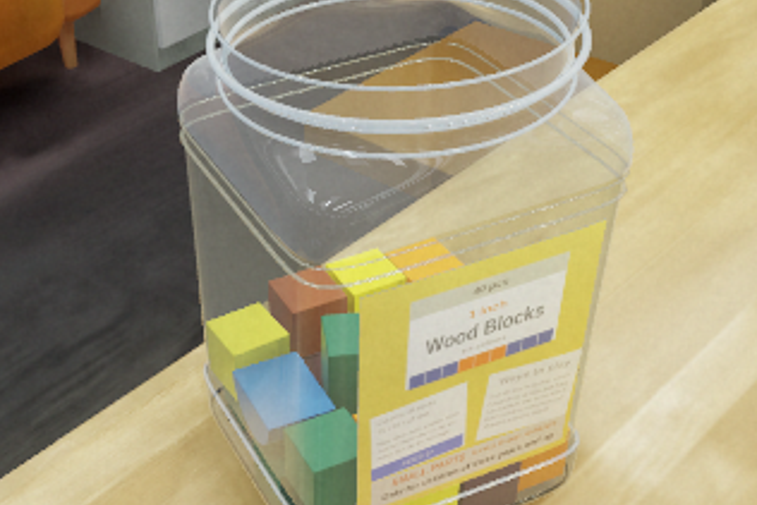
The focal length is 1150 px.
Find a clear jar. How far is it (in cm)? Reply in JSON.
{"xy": [475, 128], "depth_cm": 32.7}
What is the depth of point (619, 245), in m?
0.58
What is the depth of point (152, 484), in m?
0.47
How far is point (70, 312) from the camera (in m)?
1.80
